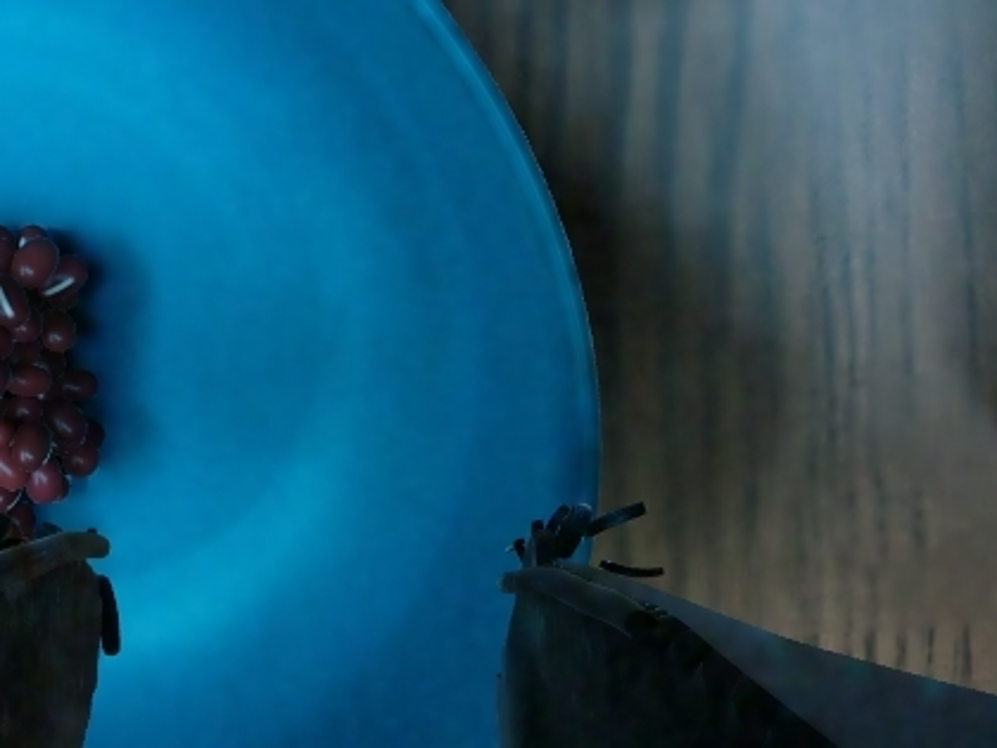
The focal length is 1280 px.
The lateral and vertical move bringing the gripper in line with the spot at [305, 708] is 0.00 meters to the left and 0.07 meters down.
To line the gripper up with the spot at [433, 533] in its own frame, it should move 0.02 meters to the right and 0.04 meters down.
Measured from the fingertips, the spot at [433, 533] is 0.10 meters away.
